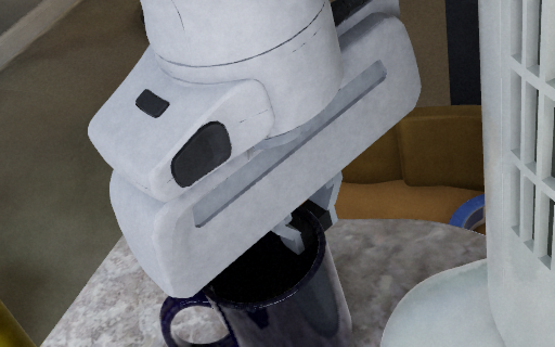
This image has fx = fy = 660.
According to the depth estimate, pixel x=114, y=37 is 2.05m from the camera.
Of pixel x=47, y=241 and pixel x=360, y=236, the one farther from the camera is pixel x=47, y=241.
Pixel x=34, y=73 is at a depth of 2.00m.
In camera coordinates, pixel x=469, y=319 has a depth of 0.37m.
